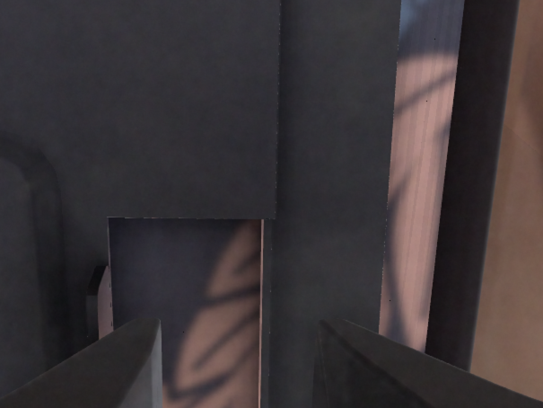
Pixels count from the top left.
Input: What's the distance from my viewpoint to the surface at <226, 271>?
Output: 0.110 metres
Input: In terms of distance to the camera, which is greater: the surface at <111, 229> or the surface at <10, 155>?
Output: The surface at <111, 229>
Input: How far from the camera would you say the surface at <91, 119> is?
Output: 0.085 metres
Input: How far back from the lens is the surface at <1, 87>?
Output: 0.083 metres
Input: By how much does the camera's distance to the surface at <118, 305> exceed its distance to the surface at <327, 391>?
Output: 0.033 metres
